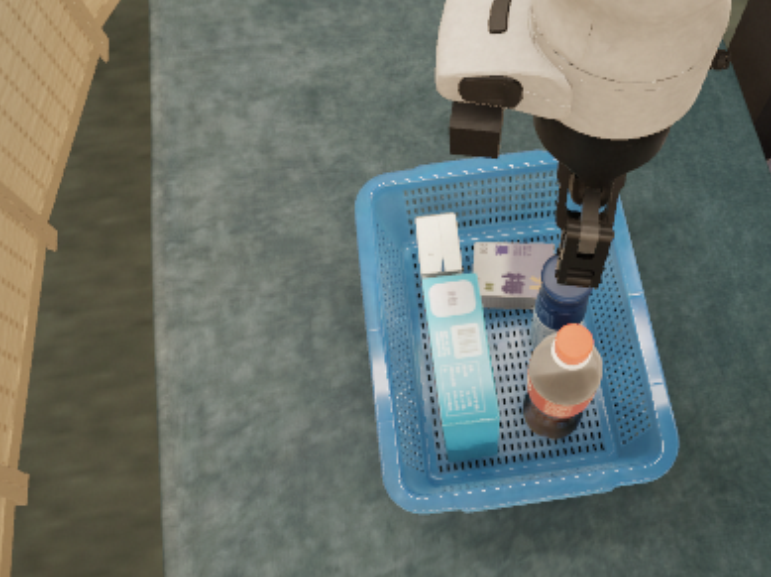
Prompt: Does the teal cookie box fit in 85 millimeters of space side to side?
Response: yep

Prompt: Let me know the depth of the cola bottle located at <569, 391>. Use mm. Just the number.
Response: 678

Prompt: If I'm looking through this camera, how far away is the teal cookie box in mm? Just the number.
Response: 696

